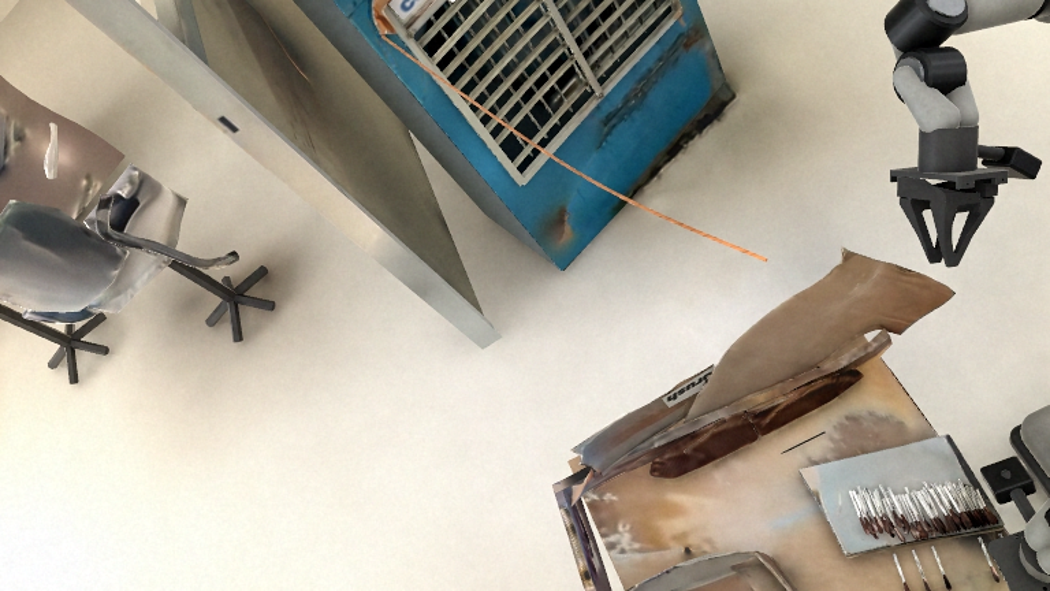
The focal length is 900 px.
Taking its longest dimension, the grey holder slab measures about 0.2 metres.
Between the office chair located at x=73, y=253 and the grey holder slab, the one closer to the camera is the grey holder slab.
